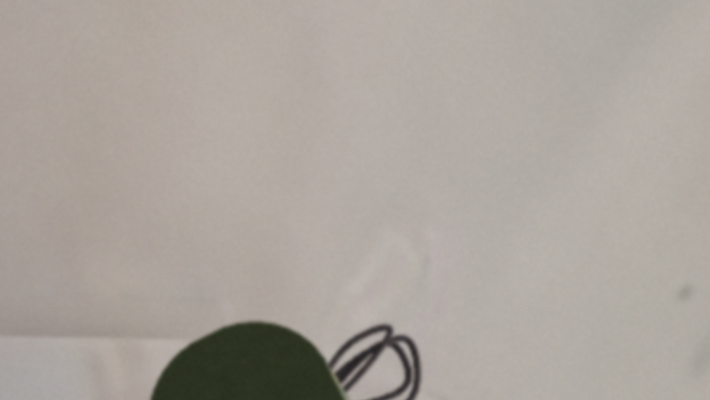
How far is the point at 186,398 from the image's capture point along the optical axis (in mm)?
860

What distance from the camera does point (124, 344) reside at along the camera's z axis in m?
1.595

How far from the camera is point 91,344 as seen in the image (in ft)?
5.209

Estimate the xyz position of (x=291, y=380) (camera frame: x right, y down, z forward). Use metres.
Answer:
(-0.014, 0.039, 0.857)

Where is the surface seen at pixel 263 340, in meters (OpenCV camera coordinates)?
(-0.020, 0.031, 0.861)

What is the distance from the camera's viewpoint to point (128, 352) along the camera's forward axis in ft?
5.229

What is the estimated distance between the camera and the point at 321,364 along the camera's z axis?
857 millimetres

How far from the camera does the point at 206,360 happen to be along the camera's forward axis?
86.2cm

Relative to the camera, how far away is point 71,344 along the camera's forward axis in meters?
1.583

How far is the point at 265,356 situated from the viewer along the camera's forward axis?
0.860 meters

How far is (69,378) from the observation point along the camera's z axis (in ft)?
5.161

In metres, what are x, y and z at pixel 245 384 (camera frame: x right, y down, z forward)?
(-0.024, 0.040, 0.858)
